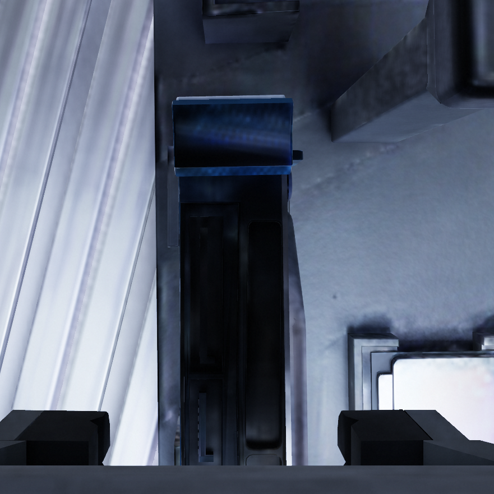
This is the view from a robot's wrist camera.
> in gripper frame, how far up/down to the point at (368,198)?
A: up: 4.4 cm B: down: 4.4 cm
A
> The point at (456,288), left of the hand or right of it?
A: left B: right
B
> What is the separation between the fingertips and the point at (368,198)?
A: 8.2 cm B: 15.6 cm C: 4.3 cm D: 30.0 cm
B
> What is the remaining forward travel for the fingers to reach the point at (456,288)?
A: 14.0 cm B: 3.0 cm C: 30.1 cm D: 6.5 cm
A
